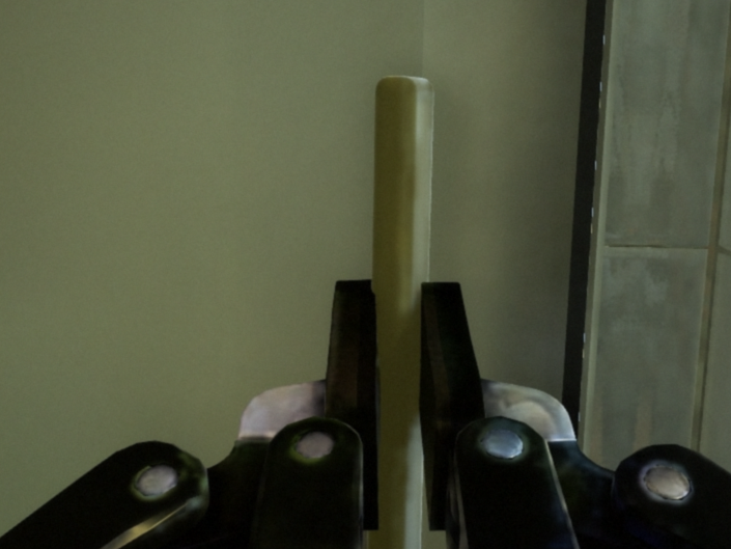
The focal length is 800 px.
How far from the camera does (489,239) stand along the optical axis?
138 millimetres

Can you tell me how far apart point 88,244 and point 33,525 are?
9.3cm

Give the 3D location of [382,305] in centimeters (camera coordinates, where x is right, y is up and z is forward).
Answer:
(0.3, -0.5, 13.1)

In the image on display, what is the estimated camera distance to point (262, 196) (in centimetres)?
15.4

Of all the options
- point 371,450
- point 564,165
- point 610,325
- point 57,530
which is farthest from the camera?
point 610,325

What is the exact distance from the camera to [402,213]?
127 millimetres

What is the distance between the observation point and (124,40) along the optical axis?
160mm

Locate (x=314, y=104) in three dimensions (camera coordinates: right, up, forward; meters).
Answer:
(-0.009, 0.031, 0.146)

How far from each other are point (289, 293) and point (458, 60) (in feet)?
0.18

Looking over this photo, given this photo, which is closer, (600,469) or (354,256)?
(600,469)

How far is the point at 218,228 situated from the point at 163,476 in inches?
2.87

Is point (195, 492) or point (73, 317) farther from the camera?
point (73, 317)

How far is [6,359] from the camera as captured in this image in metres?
0.19

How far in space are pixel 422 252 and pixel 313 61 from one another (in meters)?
0.04

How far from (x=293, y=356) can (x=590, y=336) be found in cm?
5.7

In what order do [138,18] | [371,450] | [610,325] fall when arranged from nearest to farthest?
[371,450] < [138,18] < [610,325]

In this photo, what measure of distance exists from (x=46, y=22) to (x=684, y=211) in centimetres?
24.4

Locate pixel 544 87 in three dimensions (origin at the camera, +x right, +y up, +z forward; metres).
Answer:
(0.029, 0.031, 0.131)

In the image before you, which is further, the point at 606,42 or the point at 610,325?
the point at 610,325

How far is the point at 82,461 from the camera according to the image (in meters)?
0.18

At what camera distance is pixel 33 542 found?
86mm

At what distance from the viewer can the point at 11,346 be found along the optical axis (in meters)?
0.18

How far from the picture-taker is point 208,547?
0.304ft
